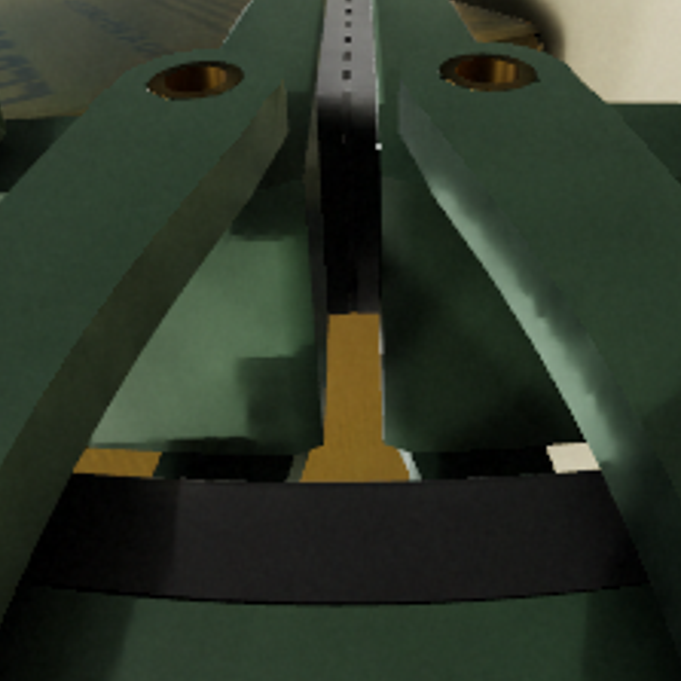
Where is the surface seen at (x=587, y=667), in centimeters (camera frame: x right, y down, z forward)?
(0.7, 1.0, 2.1)

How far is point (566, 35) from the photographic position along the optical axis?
17.3cm

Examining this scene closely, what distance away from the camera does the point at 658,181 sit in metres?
0.033

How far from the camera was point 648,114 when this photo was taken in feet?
0.159

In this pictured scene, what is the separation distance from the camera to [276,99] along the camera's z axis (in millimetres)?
43

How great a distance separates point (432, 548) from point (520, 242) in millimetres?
13

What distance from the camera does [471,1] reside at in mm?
196

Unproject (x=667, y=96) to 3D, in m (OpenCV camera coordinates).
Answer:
(0.074, -0.053, 0.156)

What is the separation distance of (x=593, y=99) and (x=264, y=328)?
0.025 m

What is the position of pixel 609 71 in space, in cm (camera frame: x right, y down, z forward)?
(6.5, -6.2, 16.7)

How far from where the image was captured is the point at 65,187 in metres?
0.035

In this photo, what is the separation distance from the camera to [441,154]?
0.038 meters

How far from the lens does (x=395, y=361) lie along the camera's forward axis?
0.053 m

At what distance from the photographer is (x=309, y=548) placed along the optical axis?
2.6cm

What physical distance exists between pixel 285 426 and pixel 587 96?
0.103ft
